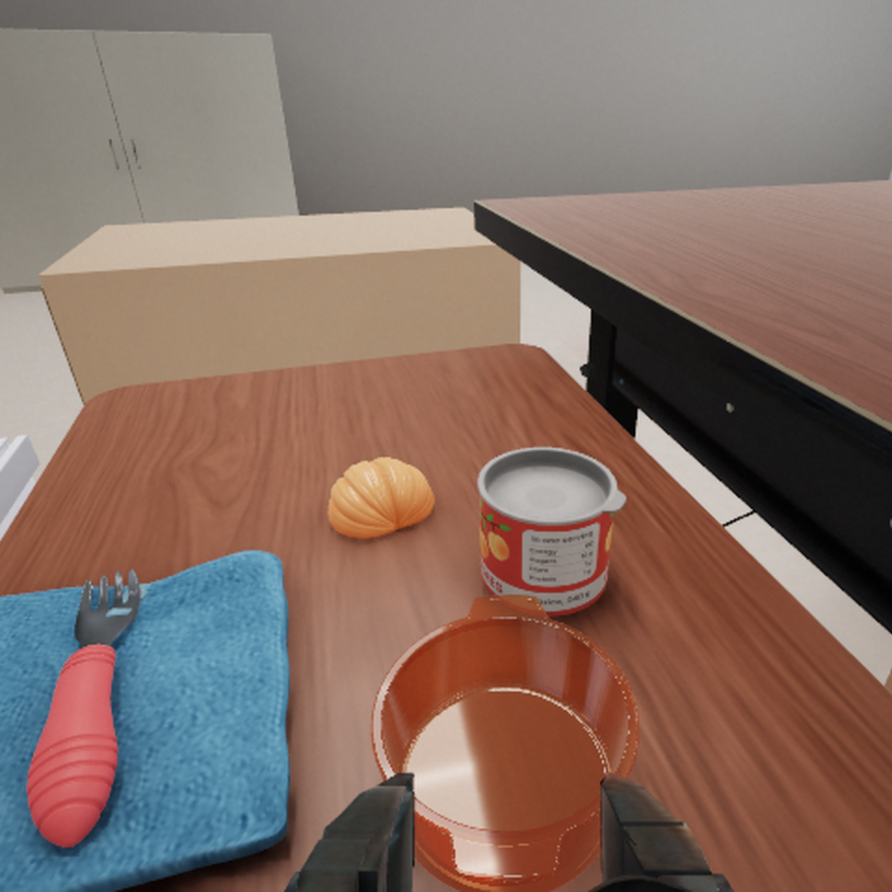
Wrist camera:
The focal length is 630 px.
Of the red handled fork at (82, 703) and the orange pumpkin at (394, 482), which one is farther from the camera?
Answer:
orange pumpkin
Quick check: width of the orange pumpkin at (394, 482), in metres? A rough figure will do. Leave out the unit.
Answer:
0.06
